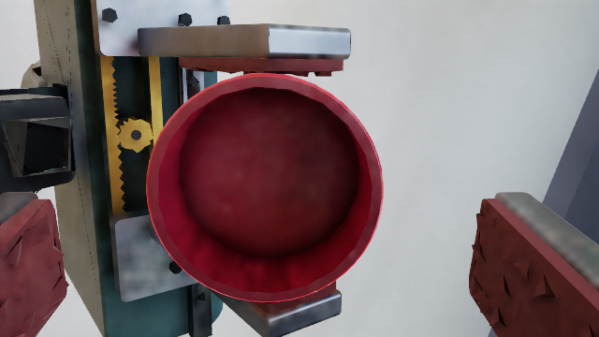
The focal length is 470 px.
- Which is closer: the point at <289, 250>, the point at <591, 260>?
- the point at <591, 260>
- What is the distance between the point at <187, 183> and the point at <94, 128>, measured point to point?
- 0.059 m
- How far into the scene is the point at <187, 183>, counting from the camera?
- 0.096 m
